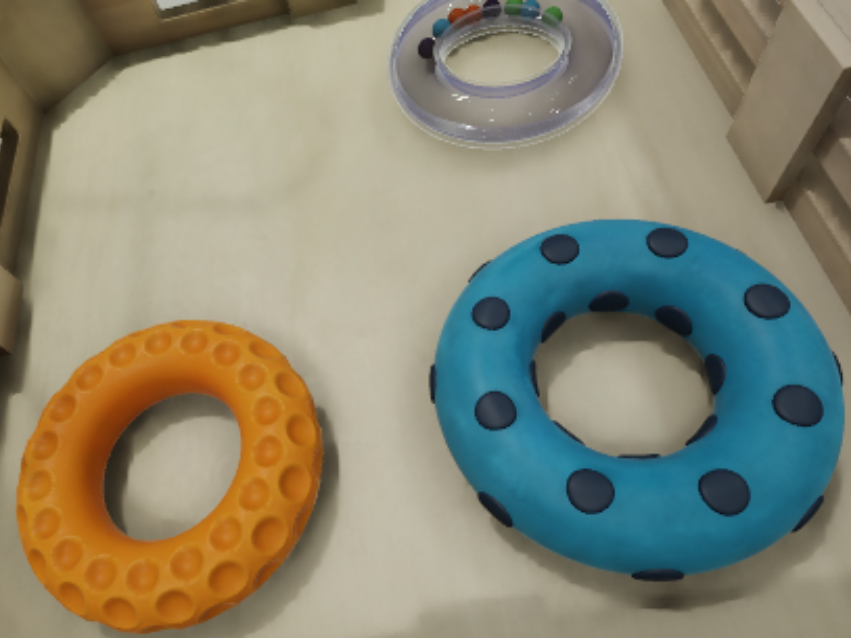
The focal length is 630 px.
What's the depth to the orange donut toy at (67, 519)?
about 165 mm

Estimate the real-world distance between the blue donut toy at (609, 509) and the orange donut toy at (67, 519).
about 134 mm

how wide would u say the orange donut toy at (67, 519) is
about 86 mm

